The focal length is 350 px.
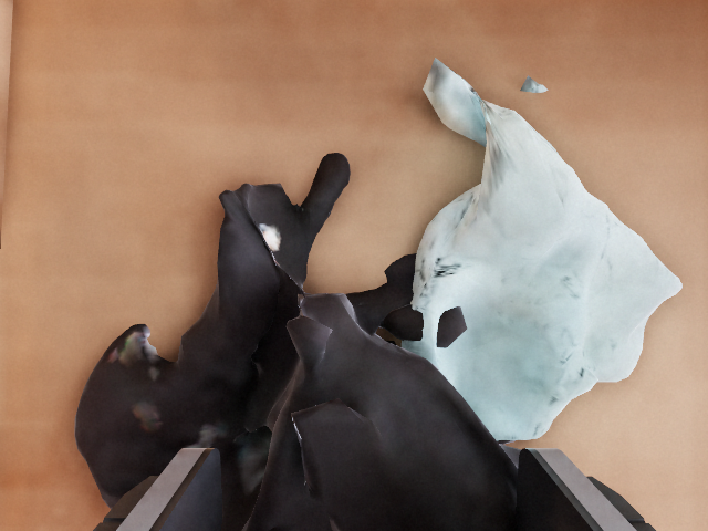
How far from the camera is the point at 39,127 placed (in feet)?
0.410

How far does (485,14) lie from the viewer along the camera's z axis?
0.419ft

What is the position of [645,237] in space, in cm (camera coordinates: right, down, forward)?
(10.3, -1.0, 12.5)

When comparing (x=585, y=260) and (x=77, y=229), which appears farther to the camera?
(x=77, y=229)

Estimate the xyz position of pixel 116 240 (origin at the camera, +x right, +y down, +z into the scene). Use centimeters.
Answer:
(-8.3, -0.9, 12.4)

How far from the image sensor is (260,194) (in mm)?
114

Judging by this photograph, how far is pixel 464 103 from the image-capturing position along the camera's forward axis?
115mm

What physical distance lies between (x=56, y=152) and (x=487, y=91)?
0.507 feet

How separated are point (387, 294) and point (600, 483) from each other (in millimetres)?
71

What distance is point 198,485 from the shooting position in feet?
0.219

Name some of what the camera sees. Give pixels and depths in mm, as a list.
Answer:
- pale mint garment (580,279): 102 mm

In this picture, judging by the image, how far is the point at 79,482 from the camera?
0.396ft

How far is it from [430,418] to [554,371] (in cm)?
4.2

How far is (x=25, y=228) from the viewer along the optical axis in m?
0.124

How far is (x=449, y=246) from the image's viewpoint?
113 mm

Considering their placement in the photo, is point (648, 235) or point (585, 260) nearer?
point (585, 260)

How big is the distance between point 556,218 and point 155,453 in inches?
5.44
